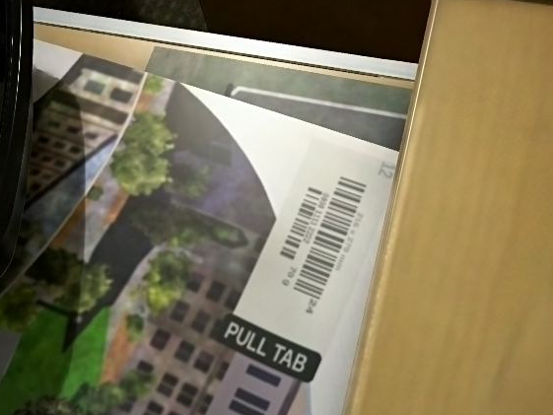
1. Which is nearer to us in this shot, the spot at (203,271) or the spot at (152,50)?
The nearer one is the spot at (203,271).
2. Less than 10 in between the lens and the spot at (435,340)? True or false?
True.
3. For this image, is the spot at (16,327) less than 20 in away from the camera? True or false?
True.
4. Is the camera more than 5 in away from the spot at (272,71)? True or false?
True.
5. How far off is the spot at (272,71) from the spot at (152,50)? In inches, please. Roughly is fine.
Around 2 in, point to point.
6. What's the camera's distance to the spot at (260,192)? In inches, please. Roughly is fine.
It's about 9 in away.
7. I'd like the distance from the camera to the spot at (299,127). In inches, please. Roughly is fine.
It's roughly 10 in from the lens.
